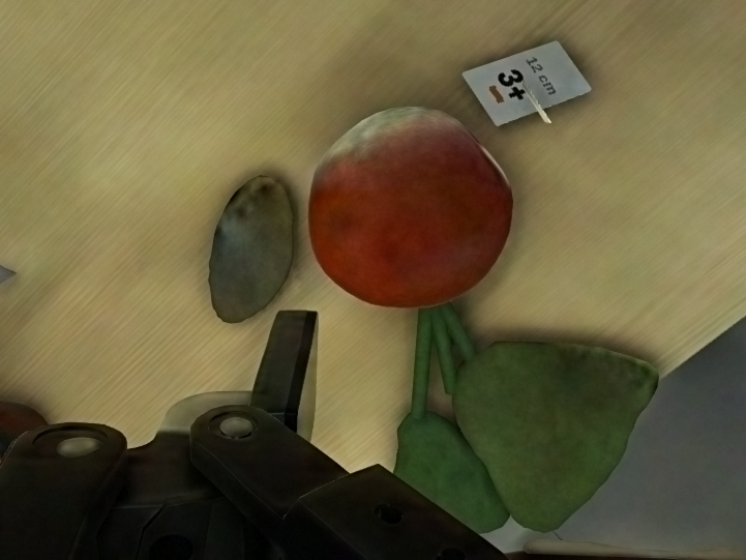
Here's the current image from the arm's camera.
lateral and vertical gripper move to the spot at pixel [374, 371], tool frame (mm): 35 to the left, then 120 down
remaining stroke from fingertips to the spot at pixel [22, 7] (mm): 283
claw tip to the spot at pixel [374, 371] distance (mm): 249
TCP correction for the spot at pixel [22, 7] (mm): 203 to the left, then 40 up
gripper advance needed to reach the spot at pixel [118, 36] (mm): 269
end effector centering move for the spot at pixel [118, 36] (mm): 155 to the left, then 28 up
